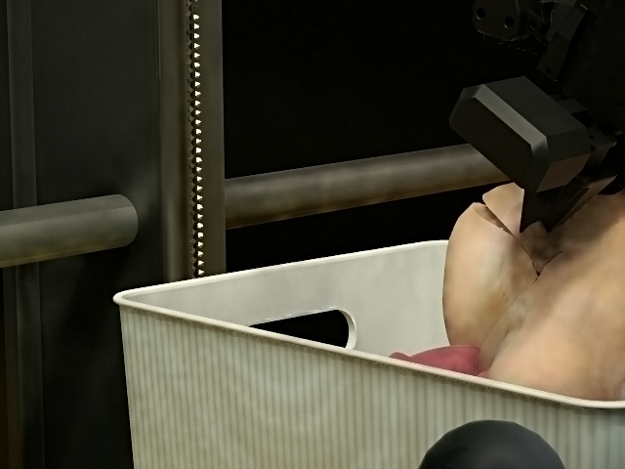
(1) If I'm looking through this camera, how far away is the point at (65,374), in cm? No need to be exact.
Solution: 146
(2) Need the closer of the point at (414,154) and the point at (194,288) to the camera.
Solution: point at (194,288)
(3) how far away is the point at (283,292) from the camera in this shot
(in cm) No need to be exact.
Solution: 124
